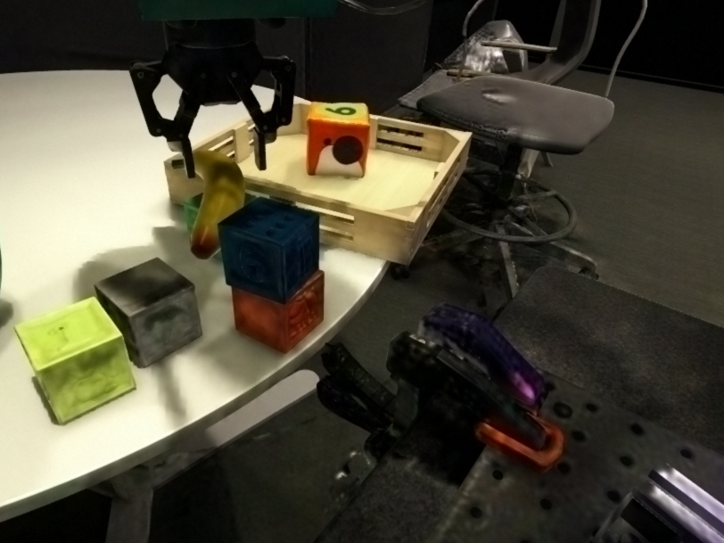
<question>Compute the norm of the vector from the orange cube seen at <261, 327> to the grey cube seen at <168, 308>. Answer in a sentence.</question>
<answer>They're about 2.9 in apart.</answer>
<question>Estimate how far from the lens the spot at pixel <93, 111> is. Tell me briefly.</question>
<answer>Looks like 33.0 in.</answer>
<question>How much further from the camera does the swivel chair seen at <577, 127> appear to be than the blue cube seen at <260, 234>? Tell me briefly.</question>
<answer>By about 38.8 in.</answer>
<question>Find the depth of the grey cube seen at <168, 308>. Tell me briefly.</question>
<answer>Close to 14.8 in.</answer>
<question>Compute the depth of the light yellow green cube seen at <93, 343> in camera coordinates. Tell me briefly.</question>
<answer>Somewhere near 13.0 in.</answer>
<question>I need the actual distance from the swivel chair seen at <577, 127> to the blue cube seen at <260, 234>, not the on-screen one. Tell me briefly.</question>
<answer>~48.5 in</answer>
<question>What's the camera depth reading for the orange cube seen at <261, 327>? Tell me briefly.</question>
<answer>About 16.0 in.</answer>
